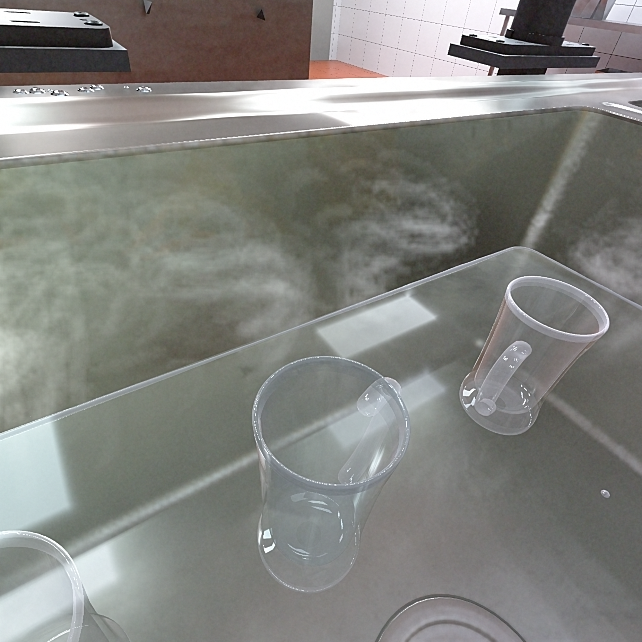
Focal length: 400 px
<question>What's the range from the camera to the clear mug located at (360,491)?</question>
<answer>6.6 inches</answer>
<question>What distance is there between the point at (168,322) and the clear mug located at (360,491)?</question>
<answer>4.9 inches</answer>
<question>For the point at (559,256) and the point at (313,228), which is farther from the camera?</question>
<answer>the point at (559,256)</answer>
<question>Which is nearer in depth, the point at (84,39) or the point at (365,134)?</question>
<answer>the point at (365,134)</answer>
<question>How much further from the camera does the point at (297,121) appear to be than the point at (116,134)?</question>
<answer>1.5 inches</answer>
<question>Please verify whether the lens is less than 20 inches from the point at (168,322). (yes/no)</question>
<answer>yes</answer>
